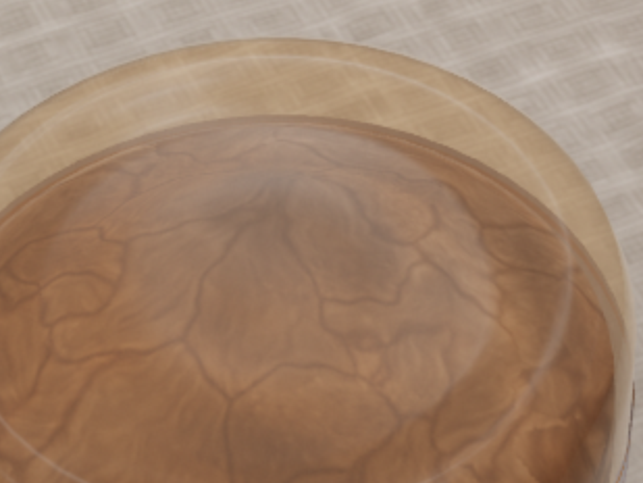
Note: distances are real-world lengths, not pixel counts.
the spot at pixel column 600, row 136 → the spot at pixel column 427, row 19 length: 3.4 centimetres
sensor-to-spot at pixel column 427, row 19 distance: 47.1 centimetres
estimated depth of the spot at pixel column 639, row 211: 44.5 centimetres
the spot at pixel column 633, row 213 depth from viewpoint: 44.5 centimetres
the spot at pixel column 625, row 94 camera distance: 46.1 centimetres
Euclidean the spot at pixel column 435, row 30–the spot at pixel column 625, row 94: 3.0 centimetres
